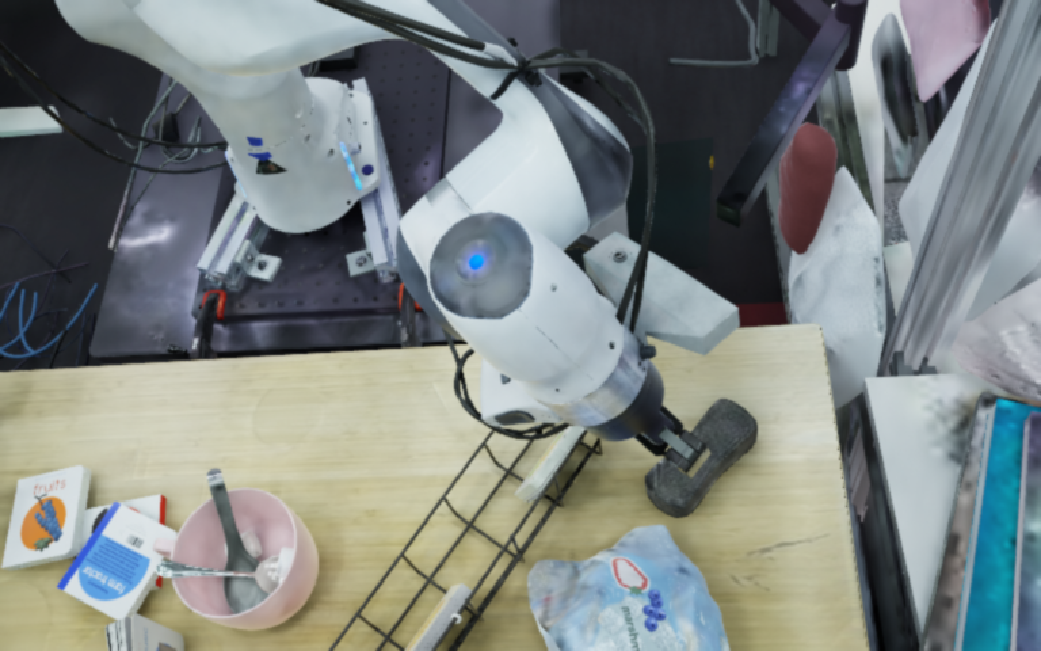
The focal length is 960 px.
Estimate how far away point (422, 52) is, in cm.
135.9
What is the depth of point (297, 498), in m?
1.022
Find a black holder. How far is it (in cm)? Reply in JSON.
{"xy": [454, 616], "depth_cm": 82.0}
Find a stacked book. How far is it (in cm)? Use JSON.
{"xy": [945, 621], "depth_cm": 87.6}
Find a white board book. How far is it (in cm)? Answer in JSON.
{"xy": [61, 509], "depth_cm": 103.7}
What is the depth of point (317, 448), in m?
1.048
